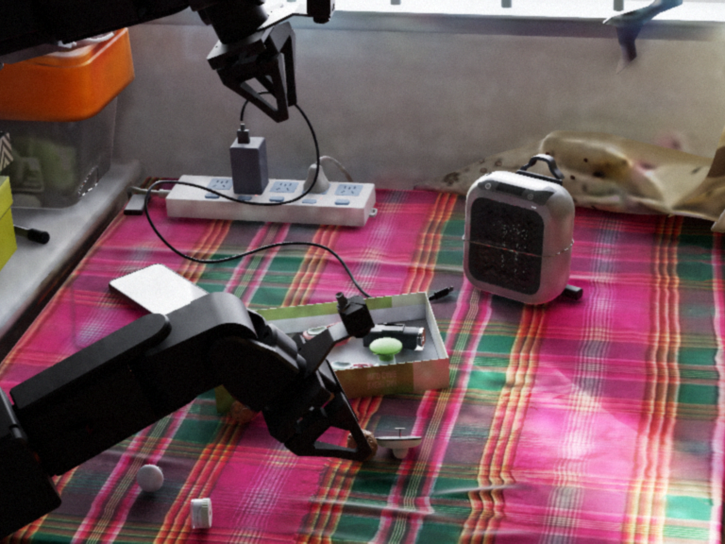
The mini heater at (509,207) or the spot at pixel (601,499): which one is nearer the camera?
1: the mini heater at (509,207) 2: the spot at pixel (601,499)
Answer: 2
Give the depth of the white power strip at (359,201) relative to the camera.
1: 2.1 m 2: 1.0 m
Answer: 1
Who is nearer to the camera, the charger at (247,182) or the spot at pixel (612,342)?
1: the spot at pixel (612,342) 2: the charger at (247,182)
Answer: 1
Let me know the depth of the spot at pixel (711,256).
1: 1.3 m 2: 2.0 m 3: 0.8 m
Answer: 2
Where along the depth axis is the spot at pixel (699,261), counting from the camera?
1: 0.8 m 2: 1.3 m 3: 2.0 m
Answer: 3
